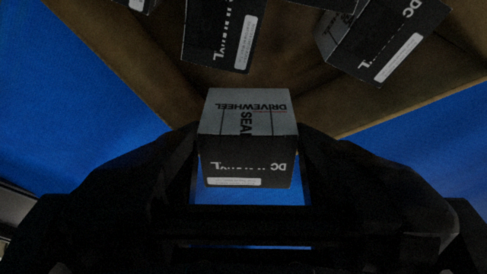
<question>Is the box at pixel (261, 148) more than 14 centimetres wide, edge to edge?</question>
<answer>No</answer>
